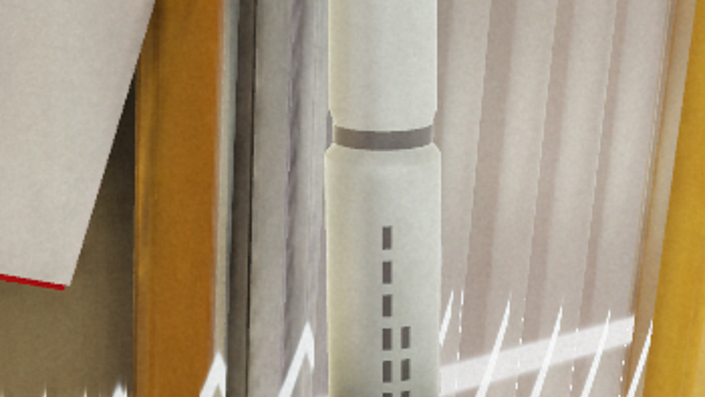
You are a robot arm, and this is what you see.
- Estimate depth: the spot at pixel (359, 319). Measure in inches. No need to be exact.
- 4 inches
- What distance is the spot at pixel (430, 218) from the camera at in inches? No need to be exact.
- 4 inches
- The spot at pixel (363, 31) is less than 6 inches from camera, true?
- yes
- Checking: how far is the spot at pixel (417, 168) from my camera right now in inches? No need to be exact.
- 3 inches
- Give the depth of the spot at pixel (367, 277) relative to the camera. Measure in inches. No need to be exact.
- 4 inches
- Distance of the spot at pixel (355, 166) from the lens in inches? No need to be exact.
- 3 inches
